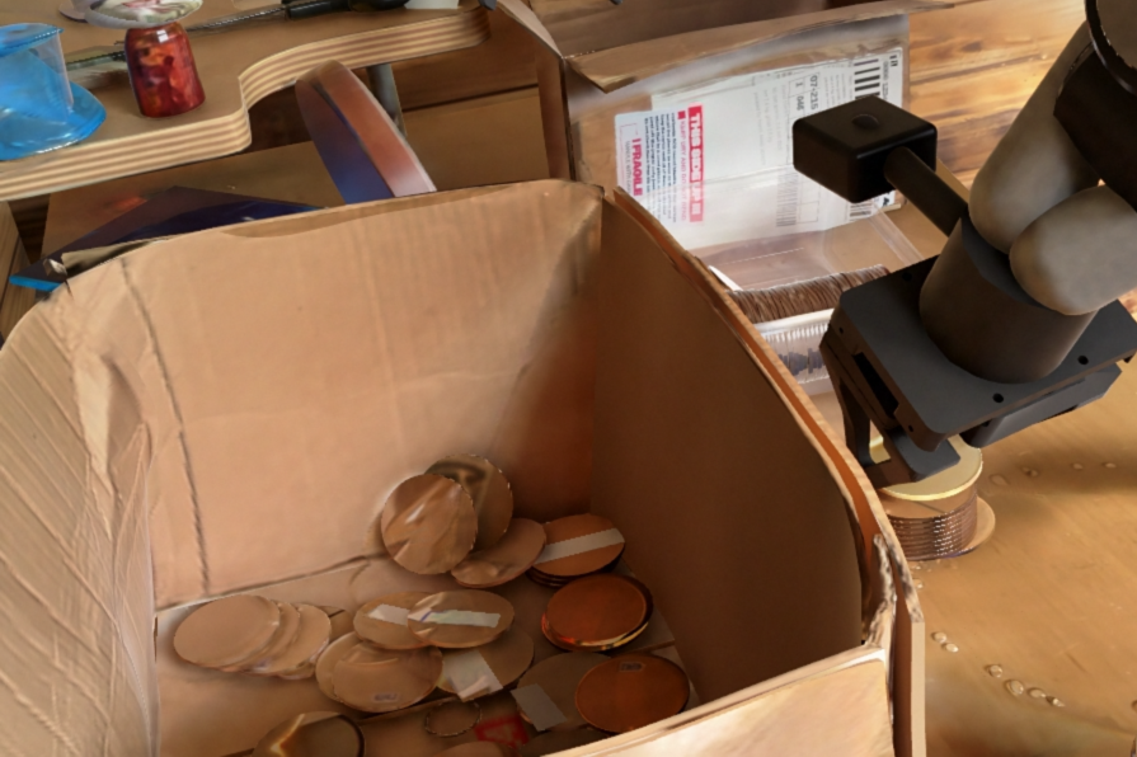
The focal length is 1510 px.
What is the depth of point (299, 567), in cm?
76.5
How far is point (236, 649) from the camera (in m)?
0.701
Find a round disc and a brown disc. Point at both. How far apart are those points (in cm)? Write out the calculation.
Round disc: pixel (578, 548), depth ≈ 74.5 cm
Brown disc: pixel (477, 484), depth ≈ 75.4 cm
Difference across the image ≈ 5.9 cm
Depth difference = 75.4 - 74.5 = 0.9 cm
Straight-line distance = √(difference across the image² + depth difference²) = √(5.9² + 0.9²) = 6.0 cm
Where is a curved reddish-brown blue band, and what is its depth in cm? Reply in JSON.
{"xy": [355, 133], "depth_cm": 74.9}
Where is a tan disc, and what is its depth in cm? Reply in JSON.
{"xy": [291, 623], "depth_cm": 71.8}
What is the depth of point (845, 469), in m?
0.480
